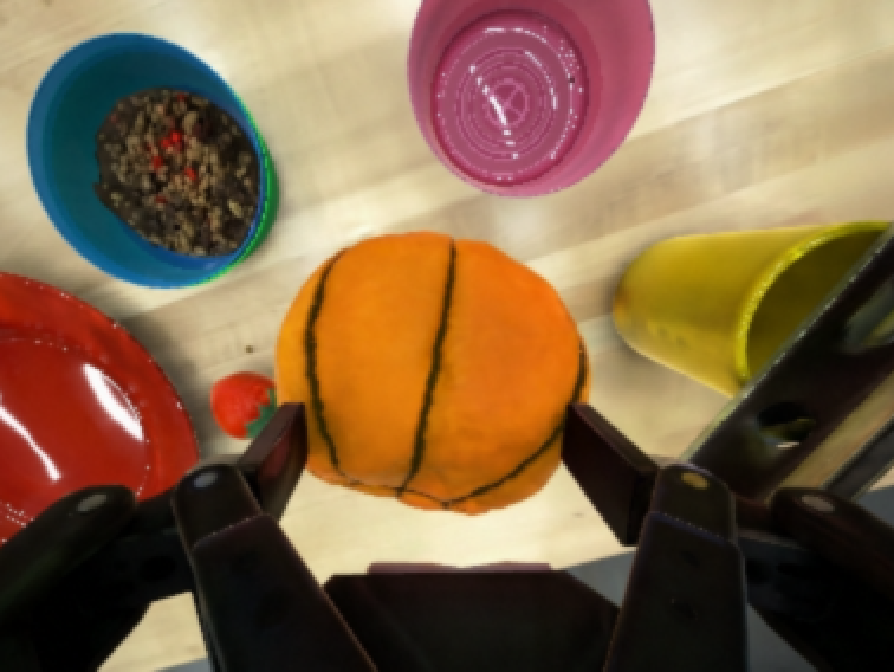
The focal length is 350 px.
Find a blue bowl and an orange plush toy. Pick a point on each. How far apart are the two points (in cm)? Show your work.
Blue bowl: at (62, 140), depth ≈ 18.7 cm
Orange plush toy: at (445, 408), depth ≈ 10.6 cm
Difference in the image plane ≈ 23.2 cm
Depth difference = 18.7 − 10.6 = 8.1 cm
Total distance = √(difference in the image plane² + depth difference²) = √(23.2² + 8.1²) = 24.6 cm
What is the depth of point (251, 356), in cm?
25.6
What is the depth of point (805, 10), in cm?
20.3
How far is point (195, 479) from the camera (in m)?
0.071
